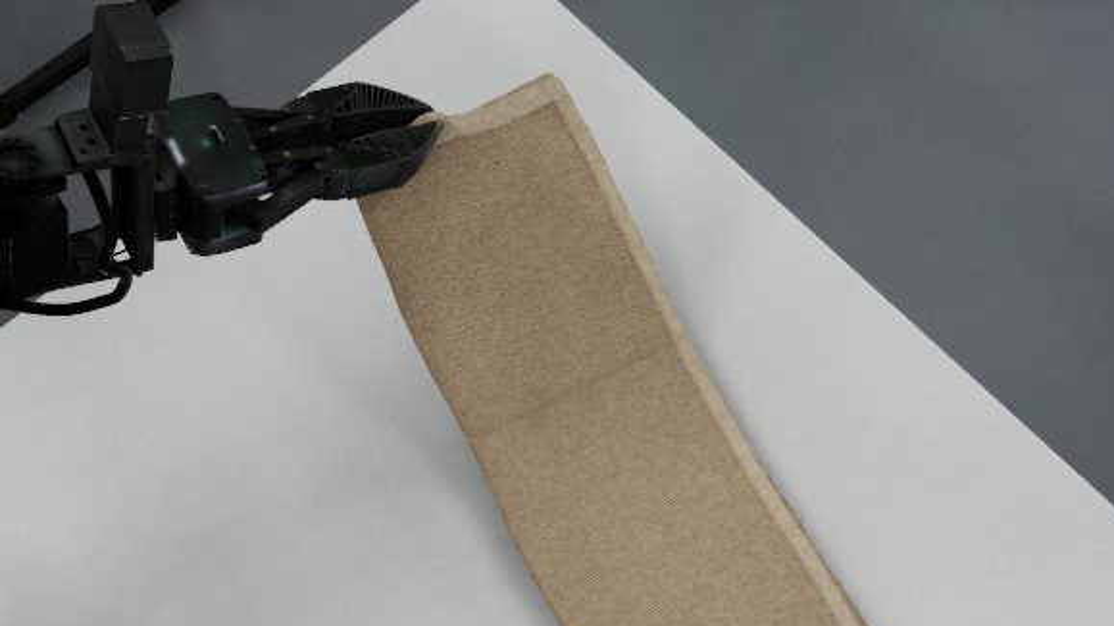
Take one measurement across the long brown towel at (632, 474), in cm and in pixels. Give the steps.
True span ≈ 16.2 cm
Edges: (513, 543), (732, 417)
Span in the image = √((732 − 513)² + (543 − 417)²) = 253 px
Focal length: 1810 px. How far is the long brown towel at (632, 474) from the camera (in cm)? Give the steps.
Depth = focal length × true span / span in the image = 1810 × 16.2 / 253 = 115.9 cm
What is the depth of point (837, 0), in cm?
228.8
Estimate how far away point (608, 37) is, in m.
2.331
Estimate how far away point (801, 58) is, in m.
2.261
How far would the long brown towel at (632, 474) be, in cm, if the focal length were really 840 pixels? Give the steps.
Depth = focal length × true span / span in the image = 840 × 16.2 / 253 = 53.8 cm
